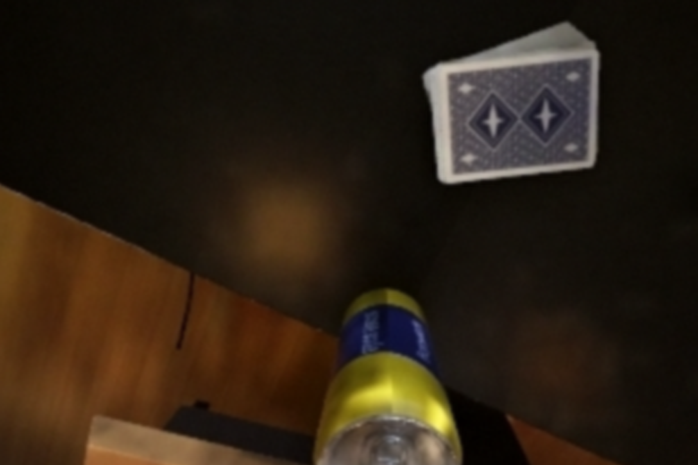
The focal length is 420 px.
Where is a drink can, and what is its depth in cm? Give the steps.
Position in the image: (409, 434)
Edges: (321, 413), (450, 413)
Apparent size = 450 - 321 = 129 px
Actual size ≈ 4.9 cm
Depth = focal length · actual size / apparent size = 420 · 4.9 / 129 = 16.0 cm
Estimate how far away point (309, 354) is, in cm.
111.1
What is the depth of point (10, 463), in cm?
120.6
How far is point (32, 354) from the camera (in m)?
1.110
